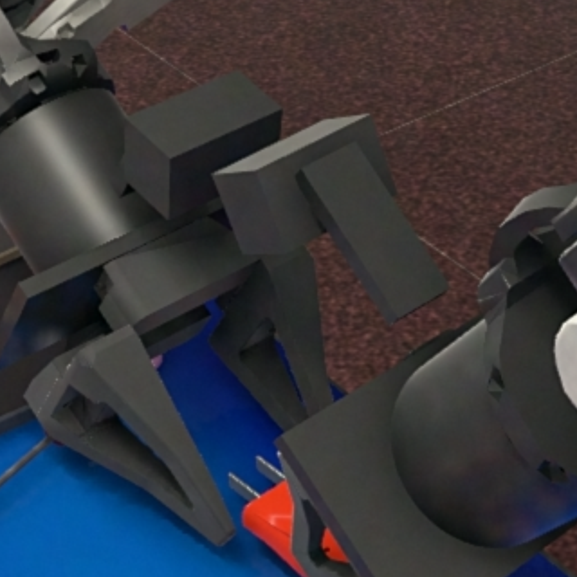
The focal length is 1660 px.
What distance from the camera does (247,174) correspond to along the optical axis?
1.481 feet

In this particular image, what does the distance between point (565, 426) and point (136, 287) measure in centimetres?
19.9

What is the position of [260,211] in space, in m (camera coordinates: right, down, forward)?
(-0.007, -0.021, 0.454)

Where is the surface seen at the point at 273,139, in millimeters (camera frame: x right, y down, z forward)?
(-4, -45, 514)

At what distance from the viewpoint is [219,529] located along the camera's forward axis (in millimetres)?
550

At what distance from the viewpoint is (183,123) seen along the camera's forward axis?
0.499 meters

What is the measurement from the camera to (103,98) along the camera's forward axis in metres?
0.584

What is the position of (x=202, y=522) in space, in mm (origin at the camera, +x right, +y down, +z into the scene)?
(-29, 78, 555)

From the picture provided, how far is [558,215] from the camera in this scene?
370 mm

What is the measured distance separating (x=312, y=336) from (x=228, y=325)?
45 mm

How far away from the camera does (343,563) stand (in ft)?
1.683

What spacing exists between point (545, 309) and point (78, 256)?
0.642ft

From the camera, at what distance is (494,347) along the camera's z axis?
0.393 m

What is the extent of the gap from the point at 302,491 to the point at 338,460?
35mm

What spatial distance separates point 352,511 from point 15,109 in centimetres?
20.9

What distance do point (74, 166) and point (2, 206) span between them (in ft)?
0.103

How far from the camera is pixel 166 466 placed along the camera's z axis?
22.41 inches

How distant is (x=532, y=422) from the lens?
38.7cm
